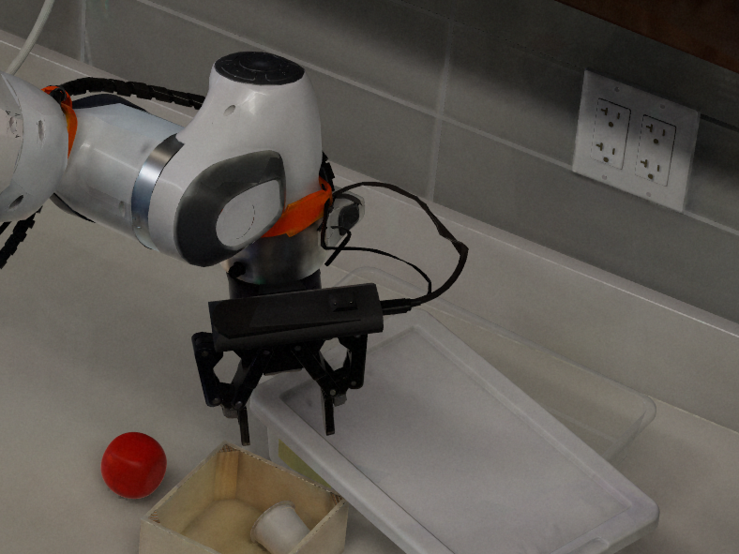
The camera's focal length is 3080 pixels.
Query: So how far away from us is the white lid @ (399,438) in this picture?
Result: 2.67 m
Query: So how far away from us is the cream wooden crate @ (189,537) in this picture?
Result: 2.72 m
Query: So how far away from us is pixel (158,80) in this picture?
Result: 3.08 m
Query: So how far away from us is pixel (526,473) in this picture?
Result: 2.65 m
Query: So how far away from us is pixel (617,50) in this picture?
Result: 2.78 m
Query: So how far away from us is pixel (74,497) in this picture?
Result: 2.76 m
